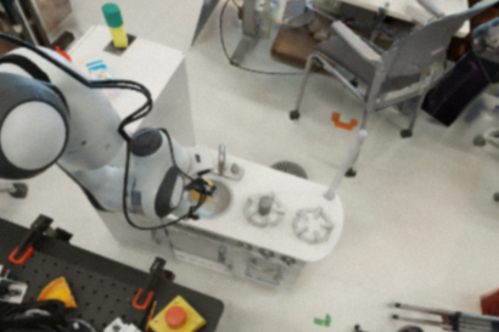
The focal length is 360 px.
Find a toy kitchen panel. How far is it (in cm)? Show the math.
Position in the image: (241, 264)
Opposite edges: (233, 262), (295, 281)
Apparent size = sqrt((295 - 233)**2 + (281 - 262)**2) = 65 px
Physical size ~ 24.7 cm
Distance = focal length * physical size / apparent size = 360 * 24.7 / 65 = 136.8 cm
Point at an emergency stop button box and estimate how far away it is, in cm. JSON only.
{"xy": [173, 320], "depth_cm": 64.8}
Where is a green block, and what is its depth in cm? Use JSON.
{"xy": [111, 9], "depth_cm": 84.8}
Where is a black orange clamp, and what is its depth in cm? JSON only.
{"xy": [145, 294], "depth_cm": 73.5}
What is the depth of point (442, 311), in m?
1.25
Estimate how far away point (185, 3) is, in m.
2.33
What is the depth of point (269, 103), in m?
2.04
